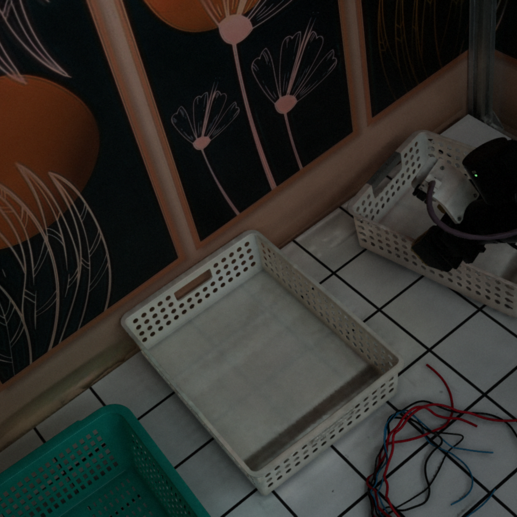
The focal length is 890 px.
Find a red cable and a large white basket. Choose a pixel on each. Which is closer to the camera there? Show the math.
Red cable: at (386, 483), depth ≈ 109.6 cm
Large white basket: at (299, 385), depth ≈ 125.4 cm
Compare the depths: 109.6 < 125.4
Closer: red cable
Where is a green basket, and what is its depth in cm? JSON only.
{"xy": [116, 424], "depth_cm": 118.1}
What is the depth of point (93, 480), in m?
1.207
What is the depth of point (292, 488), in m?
1.160
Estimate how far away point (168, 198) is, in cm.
123.5
